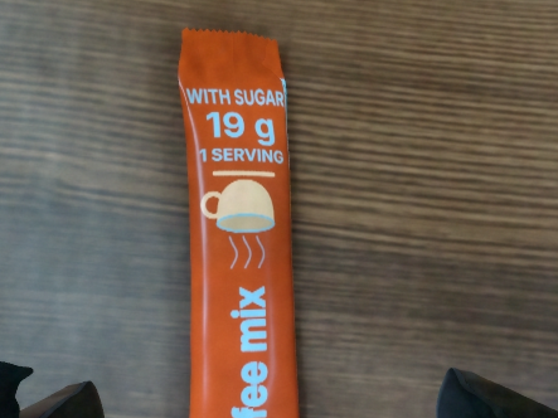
Camera distance of the point at (466, 239)?
(a) 6 inches
(b) 2 inches
(c) 4 inches
Answer: (a)
The point at (218, 3) vs the stick sachet near (236, 407): is the first one nearer the camera?
(a) No
(b) Yes
Answer: (a)
Distance of the point at (218, 3) relative to the stick sachet near (236, 407)?
(a) 2 inches
(b) 5 inches
Answer: (b)
dist the point at (86, 241) to the point at (510, 222)?
(a) 3 inches
(b) 8 inches
(c) 5 inches
Answer: (c)
How far would I have to move to get from the point at (466, 239) to the point at (523, 398) in a straight line?
(a) 3 inches
(b) 4 inches
Answer: (b)
